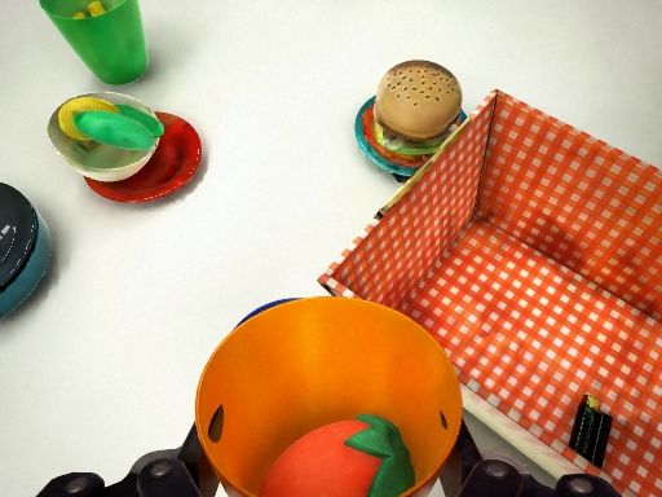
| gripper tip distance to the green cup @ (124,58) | 39.6 centimeters |
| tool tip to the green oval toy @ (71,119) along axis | 22.7 centimeters |
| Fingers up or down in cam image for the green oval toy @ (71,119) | up |
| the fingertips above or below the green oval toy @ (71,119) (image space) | below |
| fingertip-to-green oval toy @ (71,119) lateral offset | left 19.3 centimeters |
